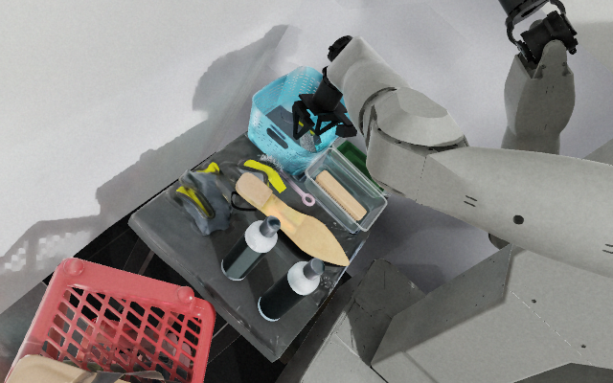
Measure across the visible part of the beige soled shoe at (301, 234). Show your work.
Real size ≈ 26.9 cm
Edges: (235, 184), (345, 267)
Size in pixels = √((345 - 235)² + (267 - 184)²) = 138 px
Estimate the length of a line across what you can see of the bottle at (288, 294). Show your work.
Real size ≈ 5.0 cm
Edges: (276, 281), (297, 303)
Size in pixels = √((297 - 276)² + (303 - 281)²) = 30 px
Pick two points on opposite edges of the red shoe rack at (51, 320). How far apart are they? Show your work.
Real size ≈ 26.1 cm
Edges: (32, 319), (215, 319)
Size in pixels = 215 - 32 = 183 px
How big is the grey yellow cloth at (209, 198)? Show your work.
Real size ≈ 12.6 cm
Edges: (185, 170), (229, 221)
Size in pixels = √((229 - 185)² + (221 - 170)²) = 67 px
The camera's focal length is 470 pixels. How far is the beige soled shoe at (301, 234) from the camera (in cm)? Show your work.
Distance = focal length · real size / size in pixels = 470 · 26.9 / 138 = 91.6 cm
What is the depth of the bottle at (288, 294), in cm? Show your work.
Distance = focal length · real size / size in pixels = 470 · 5.0 / 30 = 78.3 cm
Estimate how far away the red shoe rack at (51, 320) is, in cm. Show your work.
Distance = focal length · real size / size in pixels = 470 · 26.1 / 183 = 67.0 cm
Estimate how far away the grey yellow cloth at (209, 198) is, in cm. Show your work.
Distance = focal length · real size / size in pixels = 470 · 12.6 / 67 = 88.4 cm
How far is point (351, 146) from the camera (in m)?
1.194
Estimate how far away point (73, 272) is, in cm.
67.0
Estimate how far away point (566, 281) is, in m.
0.702
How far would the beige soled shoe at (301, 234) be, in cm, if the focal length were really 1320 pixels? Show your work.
Distance = focal length · real size / size in pixels = 1320 · 26.9 / 138 = 257.3 cm
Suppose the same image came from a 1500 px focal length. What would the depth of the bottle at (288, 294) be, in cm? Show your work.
Distance = focal length · real size / size in pixels = 1500 · 5.0 / 30 = 250.0 cm
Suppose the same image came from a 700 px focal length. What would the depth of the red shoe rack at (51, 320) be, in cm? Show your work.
Distance = focal length · real size / size in pixels = 700 · 26.1 / 183 = 99.8 cm
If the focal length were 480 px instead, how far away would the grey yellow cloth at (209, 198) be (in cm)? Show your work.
Distance = focal length · real size / size in pixels = 480 · 12.6 / 67 = 90.3 cm
